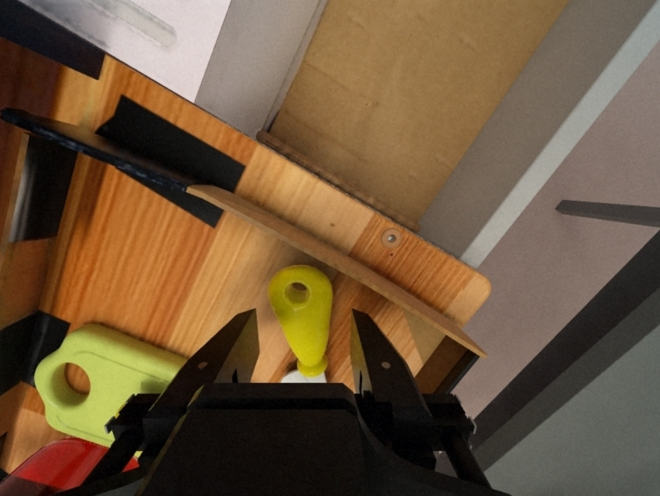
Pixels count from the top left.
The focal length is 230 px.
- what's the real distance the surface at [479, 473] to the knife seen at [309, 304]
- 0.074 meters
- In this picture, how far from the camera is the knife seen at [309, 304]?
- 0.109 meters
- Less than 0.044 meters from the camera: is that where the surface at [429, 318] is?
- no
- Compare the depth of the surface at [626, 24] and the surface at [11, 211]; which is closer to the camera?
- the surface at [11, 211]
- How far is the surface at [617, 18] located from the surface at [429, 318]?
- 0.193 meters
